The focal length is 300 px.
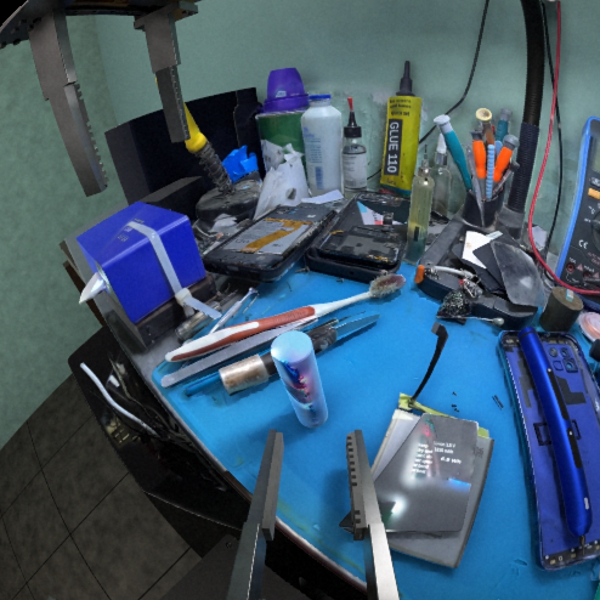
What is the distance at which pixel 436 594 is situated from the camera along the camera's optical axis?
0.271 ft

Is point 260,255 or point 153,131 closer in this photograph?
point 260,255

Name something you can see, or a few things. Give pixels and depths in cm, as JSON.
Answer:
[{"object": "blue box", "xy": [123, 260], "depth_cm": 19.3}, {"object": "slender translucent container", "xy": [419, 238], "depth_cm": 25.6}, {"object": "silver phone battery", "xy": [452, 542], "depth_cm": 9.8}]

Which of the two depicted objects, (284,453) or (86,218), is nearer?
(284,453)

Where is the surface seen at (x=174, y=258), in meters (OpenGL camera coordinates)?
(-0.101, 0.035, -0.227)

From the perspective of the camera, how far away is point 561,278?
21.2 centimetres

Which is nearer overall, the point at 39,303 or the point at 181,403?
the point at 181,403

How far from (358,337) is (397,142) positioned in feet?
0.853

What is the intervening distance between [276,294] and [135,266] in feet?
0.402

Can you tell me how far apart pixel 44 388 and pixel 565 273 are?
6.203 feet

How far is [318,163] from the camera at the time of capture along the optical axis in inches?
15.08

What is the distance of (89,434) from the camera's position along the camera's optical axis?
0.976 m

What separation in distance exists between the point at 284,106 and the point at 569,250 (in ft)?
1.272

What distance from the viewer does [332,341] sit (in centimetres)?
20.6

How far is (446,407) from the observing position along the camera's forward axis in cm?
16.3

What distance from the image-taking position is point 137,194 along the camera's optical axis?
43.0 centimetres

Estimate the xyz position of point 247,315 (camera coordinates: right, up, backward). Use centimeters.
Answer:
(-4.4, -1.2, -25.0)

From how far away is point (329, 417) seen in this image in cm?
17.1
